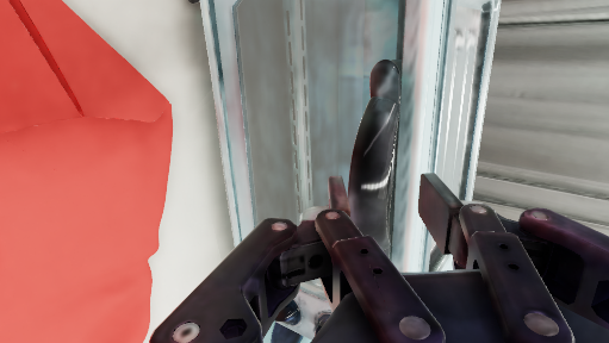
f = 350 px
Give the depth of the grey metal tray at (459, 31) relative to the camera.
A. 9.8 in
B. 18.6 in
A
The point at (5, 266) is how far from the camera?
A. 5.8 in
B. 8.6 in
B
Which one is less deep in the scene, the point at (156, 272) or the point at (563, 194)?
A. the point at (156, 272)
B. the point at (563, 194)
A
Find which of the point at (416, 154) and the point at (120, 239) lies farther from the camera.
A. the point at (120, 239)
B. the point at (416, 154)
A
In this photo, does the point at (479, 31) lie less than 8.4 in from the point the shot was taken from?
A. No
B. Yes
A
